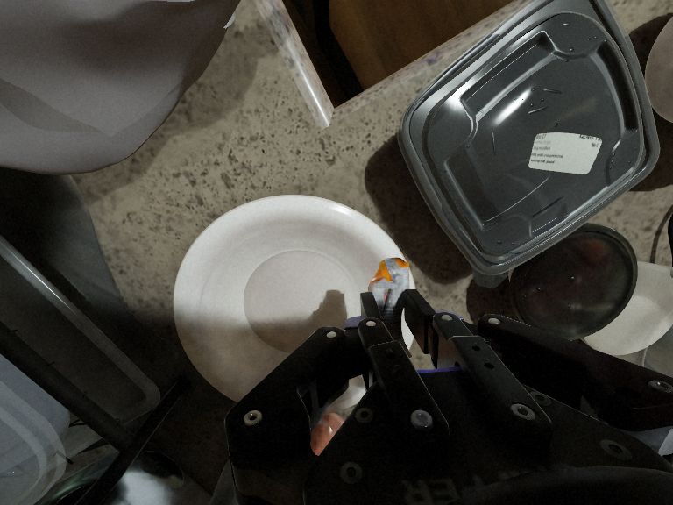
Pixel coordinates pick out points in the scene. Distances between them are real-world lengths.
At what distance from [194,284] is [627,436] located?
0.265 metres

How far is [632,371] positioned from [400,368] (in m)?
0.072

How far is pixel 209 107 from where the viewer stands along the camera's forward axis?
0.795ft

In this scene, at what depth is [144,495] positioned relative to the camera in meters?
0.326

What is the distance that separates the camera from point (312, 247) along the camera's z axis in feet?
0.868

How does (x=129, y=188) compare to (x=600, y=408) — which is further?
(x=129, y=188)

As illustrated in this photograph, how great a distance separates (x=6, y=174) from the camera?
0.252 meters

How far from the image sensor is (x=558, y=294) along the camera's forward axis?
0.784ft

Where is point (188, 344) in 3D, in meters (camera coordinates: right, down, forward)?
(-0.140, 0.087, 0.255)

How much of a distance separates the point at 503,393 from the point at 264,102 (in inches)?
10.47

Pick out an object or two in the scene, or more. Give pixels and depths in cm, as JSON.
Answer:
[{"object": "plastic container", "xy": [425, 95], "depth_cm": 18.7}, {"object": "black dish rack", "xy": [109, 434], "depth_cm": 22.7}]

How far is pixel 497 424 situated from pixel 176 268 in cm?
29.7

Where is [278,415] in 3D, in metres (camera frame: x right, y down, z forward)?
(-0.017, 0.046, 0.077)

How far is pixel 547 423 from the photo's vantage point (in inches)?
2.53

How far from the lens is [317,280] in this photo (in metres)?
0.276

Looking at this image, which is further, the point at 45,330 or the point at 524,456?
the point at 45,330

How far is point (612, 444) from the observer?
0.064m

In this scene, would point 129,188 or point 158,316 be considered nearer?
point 129,188
